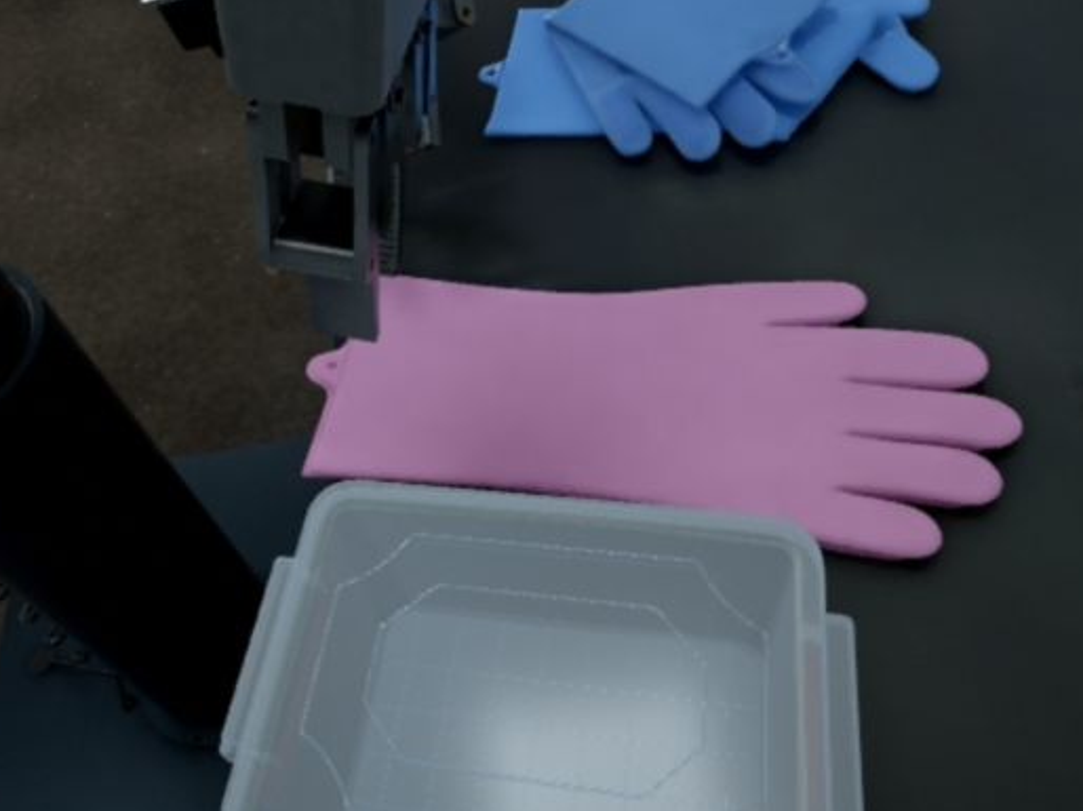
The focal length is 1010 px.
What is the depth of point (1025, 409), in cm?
48.0
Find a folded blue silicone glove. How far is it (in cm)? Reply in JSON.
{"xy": [614, 41], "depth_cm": 64.5}
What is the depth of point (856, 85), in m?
0.630
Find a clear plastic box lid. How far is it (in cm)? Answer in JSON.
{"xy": [616, 704], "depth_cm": 33.5}
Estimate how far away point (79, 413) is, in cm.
67.6
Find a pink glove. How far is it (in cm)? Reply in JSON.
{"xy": [603, 409], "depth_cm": 49.9}
